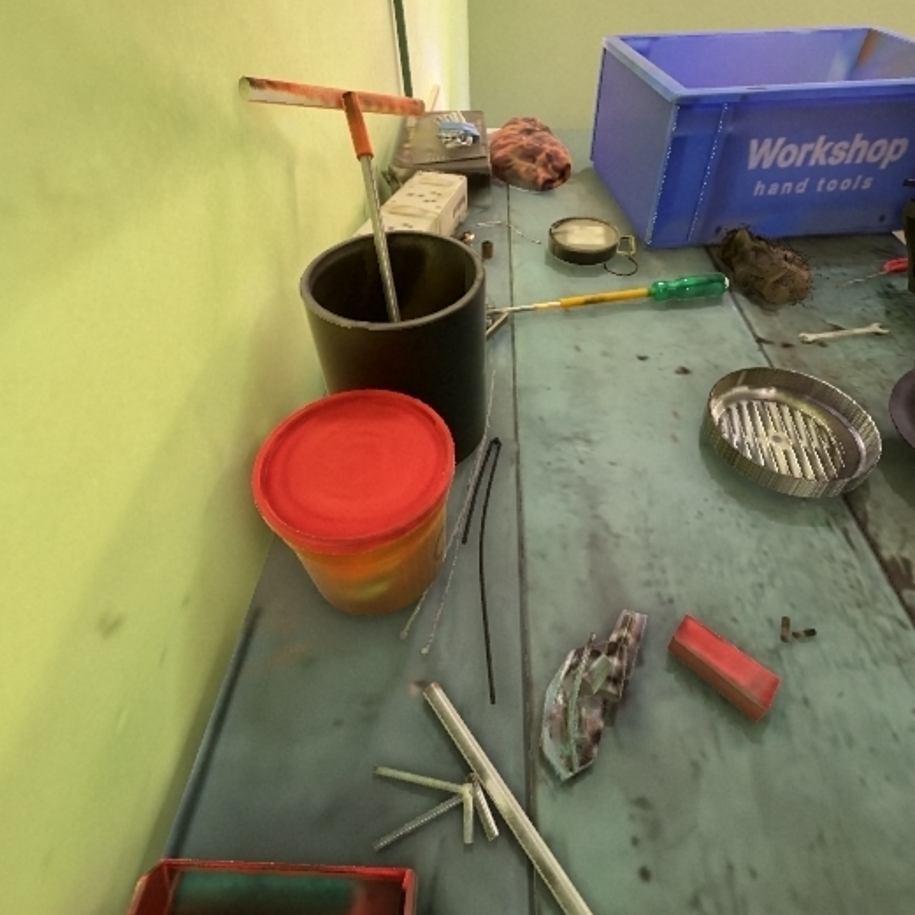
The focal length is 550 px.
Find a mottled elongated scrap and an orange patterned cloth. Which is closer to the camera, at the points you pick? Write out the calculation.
Mottled elongated scrap: pixel (562, 719), depth ≈ 27.7 cm
Orange patterned cloth: pixel (510, 151), depth ≈ 79.6 cm
Comparison: 27.7 < 79.6
Closer: mottled elongated scrap
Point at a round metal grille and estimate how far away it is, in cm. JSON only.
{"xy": [856, 434], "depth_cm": 41.5}
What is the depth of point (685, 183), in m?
0.593
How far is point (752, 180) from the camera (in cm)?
59.8
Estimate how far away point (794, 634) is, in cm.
31.5
